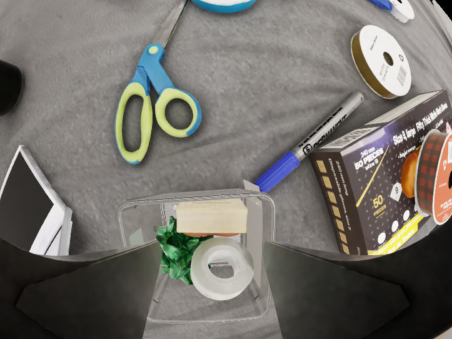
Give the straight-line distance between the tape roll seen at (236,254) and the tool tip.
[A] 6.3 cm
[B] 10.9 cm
[A] 6.3 cm

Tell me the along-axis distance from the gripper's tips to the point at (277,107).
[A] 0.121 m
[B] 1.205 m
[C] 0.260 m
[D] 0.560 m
[A] 0.121 m

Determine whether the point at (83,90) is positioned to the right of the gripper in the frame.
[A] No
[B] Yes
[A] No

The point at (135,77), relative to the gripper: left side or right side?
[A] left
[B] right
[A] left

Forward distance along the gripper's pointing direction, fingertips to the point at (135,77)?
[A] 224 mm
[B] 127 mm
[B] 127 mm

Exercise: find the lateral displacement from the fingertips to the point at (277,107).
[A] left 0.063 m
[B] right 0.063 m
[B] right 0.063 m

